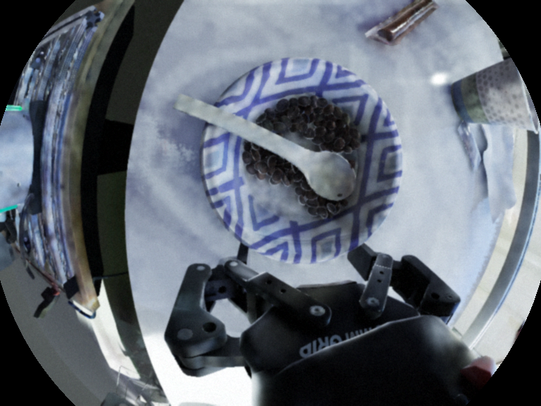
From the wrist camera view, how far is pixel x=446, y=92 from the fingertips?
26.6 cm
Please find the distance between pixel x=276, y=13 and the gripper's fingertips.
22.5 cm
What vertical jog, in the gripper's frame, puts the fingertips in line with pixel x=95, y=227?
down: 3.2 cm
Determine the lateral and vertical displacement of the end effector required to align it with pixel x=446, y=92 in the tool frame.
right: 19.9 cm; up: 17.7 cm
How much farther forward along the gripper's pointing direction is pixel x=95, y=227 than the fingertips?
10.7 cm
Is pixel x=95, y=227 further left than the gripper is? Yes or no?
yes
